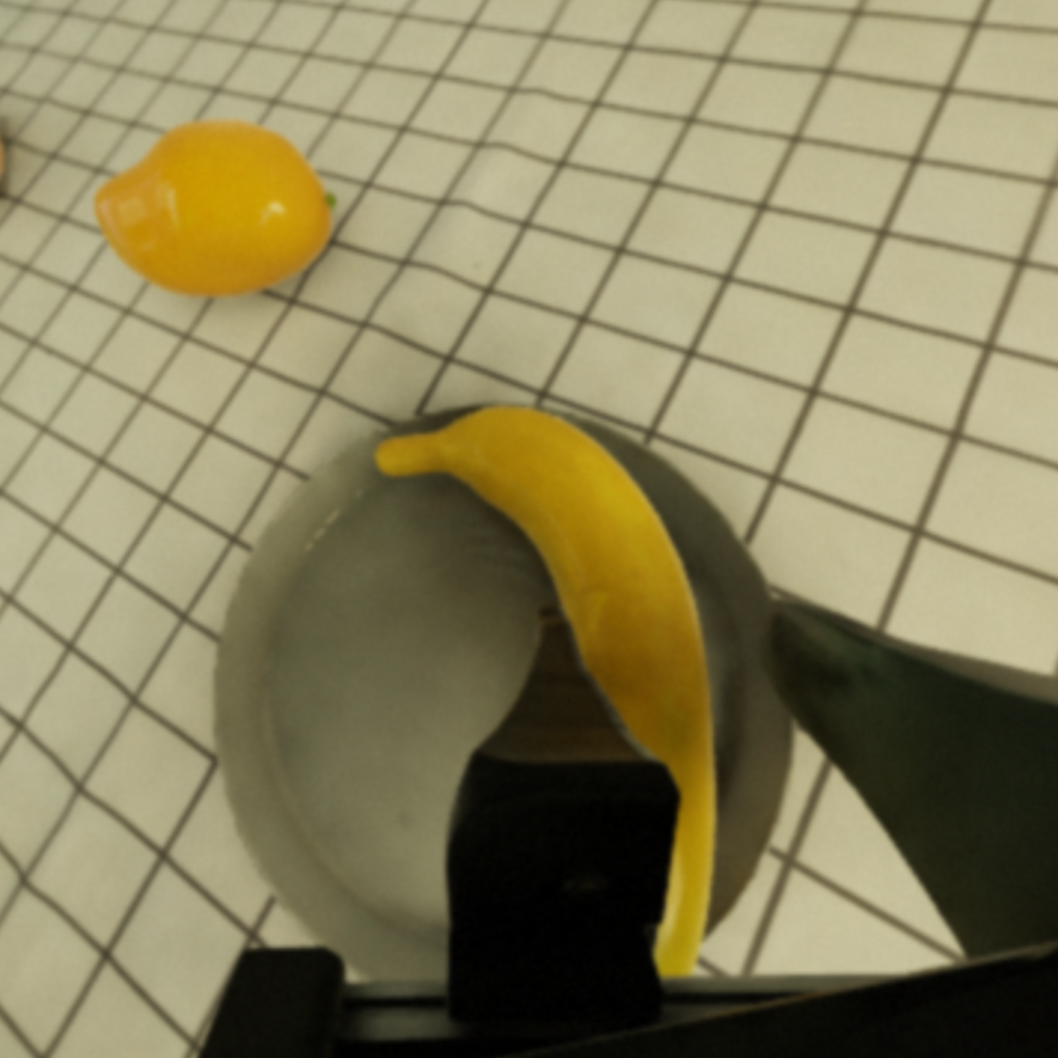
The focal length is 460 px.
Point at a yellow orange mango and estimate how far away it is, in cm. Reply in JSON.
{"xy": [242, 191], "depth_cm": 19.1}
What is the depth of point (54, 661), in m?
0.212
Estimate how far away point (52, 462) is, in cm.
24.1
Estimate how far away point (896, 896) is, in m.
0.137
